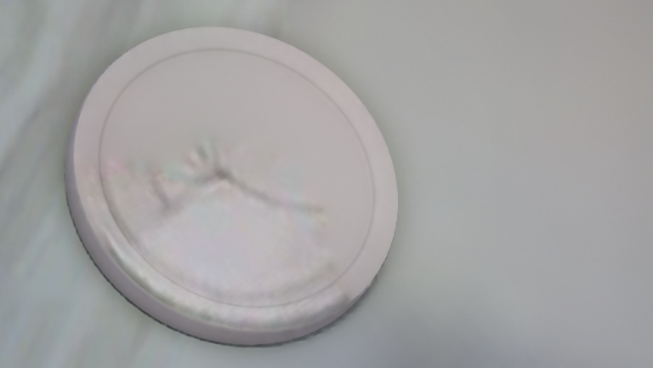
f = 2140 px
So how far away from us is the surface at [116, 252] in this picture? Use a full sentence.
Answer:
The distance between the camera and the surface at [116, 252] comes out to 0.474 m.
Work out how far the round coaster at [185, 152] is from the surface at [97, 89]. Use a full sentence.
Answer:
The round coaster at [185, 152] and the surface at [97, 89] are 0.025 m apart.
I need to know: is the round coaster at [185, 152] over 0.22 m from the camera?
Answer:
yes
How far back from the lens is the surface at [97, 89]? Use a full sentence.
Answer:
The estimated depth of the surface at [97, 89] from the camera is 0.491 m.
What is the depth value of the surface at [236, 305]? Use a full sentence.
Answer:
The surface at [236, 305] has a depth from the camera of 0.479 m.
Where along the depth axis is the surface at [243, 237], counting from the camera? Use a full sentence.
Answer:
The distance between the camera and the surface at [243, 237] comes out to 0.487 m.
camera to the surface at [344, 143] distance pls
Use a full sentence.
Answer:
In this image, the depth of the surface at [344, 143] is roughly 0.508 m.
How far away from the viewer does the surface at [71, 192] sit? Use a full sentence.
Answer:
The surface at [71, 192] has a depth from the camera of 0.481 m.
